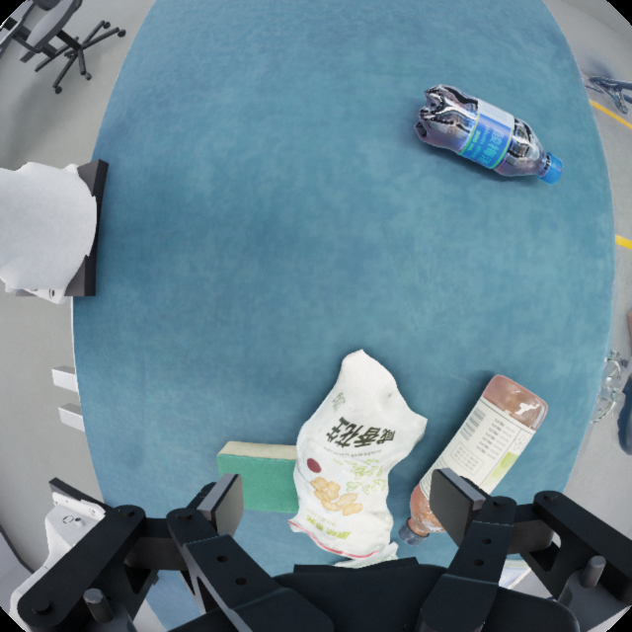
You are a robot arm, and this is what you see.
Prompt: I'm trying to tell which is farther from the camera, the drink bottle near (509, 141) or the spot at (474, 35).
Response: The spot at (474, 35)

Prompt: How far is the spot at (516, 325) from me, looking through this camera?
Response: ~245 mm

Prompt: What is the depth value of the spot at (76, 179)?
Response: ~253 mm

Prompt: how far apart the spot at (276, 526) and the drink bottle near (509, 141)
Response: ~462 mm

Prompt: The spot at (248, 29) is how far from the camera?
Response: ~245 mm

